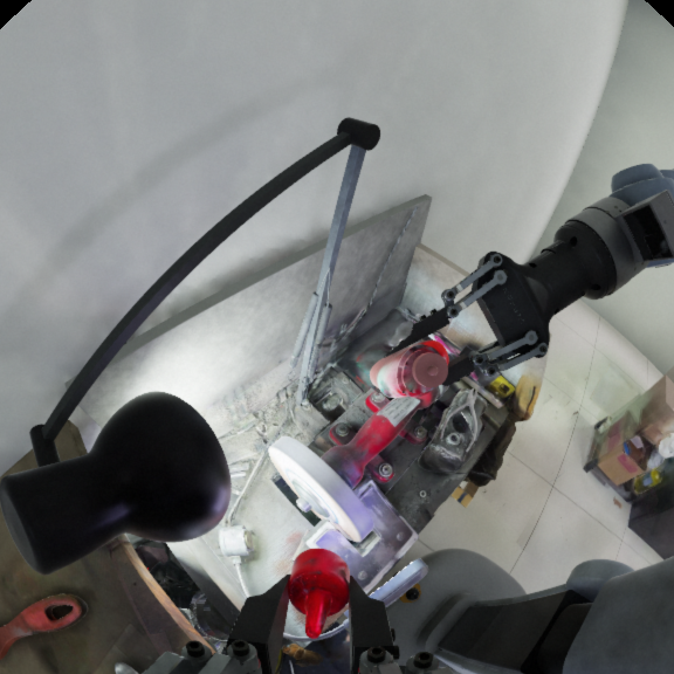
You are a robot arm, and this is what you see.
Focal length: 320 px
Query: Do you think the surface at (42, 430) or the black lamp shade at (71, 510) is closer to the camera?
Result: black lamp shade at (71, 510)
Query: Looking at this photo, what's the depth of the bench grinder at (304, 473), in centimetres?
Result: 27.0
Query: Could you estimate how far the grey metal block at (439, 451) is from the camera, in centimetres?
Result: 37.2
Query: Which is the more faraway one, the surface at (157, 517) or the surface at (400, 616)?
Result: surface at (400, 616)
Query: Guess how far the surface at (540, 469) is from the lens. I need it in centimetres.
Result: 124.9
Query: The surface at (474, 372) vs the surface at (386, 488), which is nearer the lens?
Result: surface at (386, 488)
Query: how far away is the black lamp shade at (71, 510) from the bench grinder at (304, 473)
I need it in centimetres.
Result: 19.7
